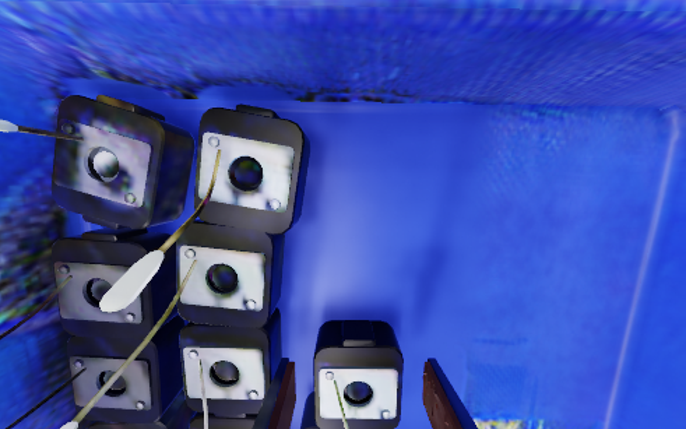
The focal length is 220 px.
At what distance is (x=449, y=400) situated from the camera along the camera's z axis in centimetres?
8.2

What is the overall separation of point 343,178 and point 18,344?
17.5 cm

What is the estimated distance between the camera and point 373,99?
11.2 cm

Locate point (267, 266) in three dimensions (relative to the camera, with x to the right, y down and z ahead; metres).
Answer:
(-0.036, 0.024, 0.102)

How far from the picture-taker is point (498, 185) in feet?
0.397

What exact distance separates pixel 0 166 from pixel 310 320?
6.38 inches

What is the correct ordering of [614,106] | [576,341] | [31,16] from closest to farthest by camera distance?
[31,16]
[614,106]
[576,341]

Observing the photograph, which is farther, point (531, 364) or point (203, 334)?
point (531, 364)

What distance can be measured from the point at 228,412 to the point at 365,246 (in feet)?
0.373

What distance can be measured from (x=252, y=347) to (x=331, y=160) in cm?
10.4

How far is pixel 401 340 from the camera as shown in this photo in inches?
5.31

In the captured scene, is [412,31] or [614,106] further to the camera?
[614,106]

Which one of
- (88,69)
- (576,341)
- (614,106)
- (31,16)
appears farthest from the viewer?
(576,341)

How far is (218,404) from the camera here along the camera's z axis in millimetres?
112

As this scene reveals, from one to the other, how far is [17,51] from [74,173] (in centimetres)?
4.4

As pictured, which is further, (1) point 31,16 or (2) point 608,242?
(2) point 608,242

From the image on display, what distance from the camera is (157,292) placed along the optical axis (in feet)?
0.353

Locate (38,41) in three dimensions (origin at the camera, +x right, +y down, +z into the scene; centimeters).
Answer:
(-10.2, -5.8, 7.1)

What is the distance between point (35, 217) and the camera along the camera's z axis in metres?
0.106

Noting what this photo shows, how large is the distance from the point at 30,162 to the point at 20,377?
4.05 inches

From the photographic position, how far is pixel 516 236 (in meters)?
0.125

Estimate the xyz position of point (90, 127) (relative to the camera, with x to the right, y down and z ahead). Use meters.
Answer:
(-0.108, -0.037, 0.091)

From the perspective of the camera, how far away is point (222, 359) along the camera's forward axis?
0.351ft
